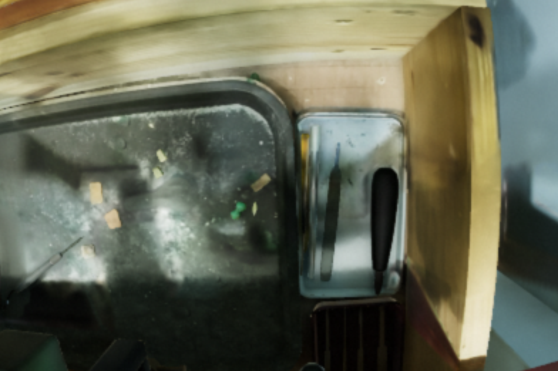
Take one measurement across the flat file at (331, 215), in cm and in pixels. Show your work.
Physical size ≈ 14.2 cm
Edges: (325, 281), (339, 142)
Size in pixels = √((339 − 325)² + (281 − 142)²) = 140 px
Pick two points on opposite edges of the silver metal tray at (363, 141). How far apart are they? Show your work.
Physical size ≈ 18.8 cm
Edges: (350, 112), (350, 297)
Size in pixels = 297 − 112 = 185 px
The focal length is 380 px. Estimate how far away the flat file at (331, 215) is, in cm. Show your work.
Distance = focal length × physical size ÷ size in pixels = 380 × 14.2 ÷ 140 = 38.5 cm
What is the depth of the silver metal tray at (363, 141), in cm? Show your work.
Distance = focal length × physical size ÷ size in pixels = 380 × 18.8 ÷ 185 = 38.6 cm
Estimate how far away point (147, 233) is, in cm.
37.4
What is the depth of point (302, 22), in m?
0.241
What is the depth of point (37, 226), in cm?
37.0
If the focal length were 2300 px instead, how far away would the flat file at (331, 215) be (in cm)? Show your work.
Distance = focal length × physical size ÷ size in pixels = 2300 × 14.2 ÷ 140 = 233.3 cm
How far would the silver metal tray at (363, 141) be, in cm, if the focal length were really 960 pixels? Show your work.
Distance = focal length × physical size ÷ size in pixels = 960 × 18.8 ÷ 185 = 97.6 cm
